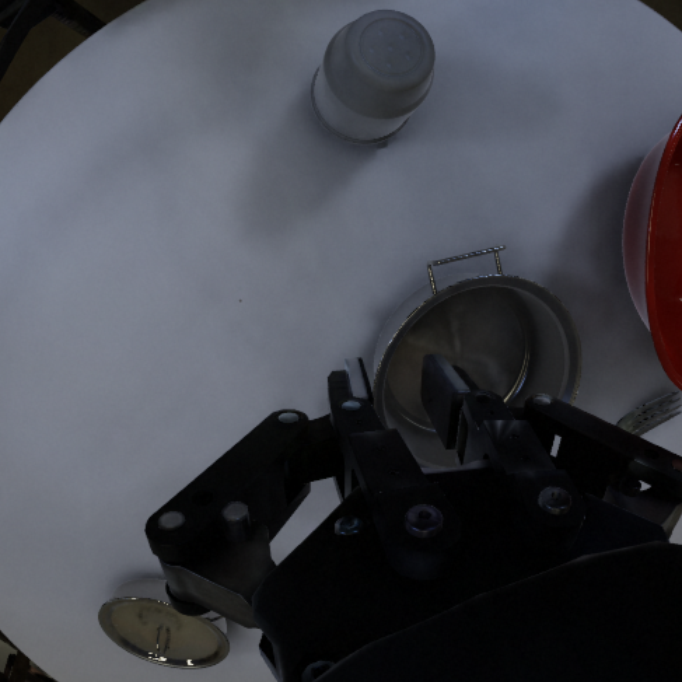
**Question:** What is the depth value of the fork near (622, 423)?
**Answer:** roughly 24.6 centimeters

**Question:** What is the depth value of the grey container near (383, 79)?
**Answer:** roughly 11.0 centimeters

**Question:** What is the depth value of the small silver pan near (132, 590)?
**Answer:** roughly 24.2 centimeters

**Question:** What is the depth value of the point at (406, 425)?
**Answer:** roughly 22.6 centimeters

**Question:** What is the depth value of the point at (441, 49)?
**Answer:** roughly 16.9 centimeters

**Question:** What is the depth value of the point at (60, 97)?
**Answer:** roughly 15.8 centimeters

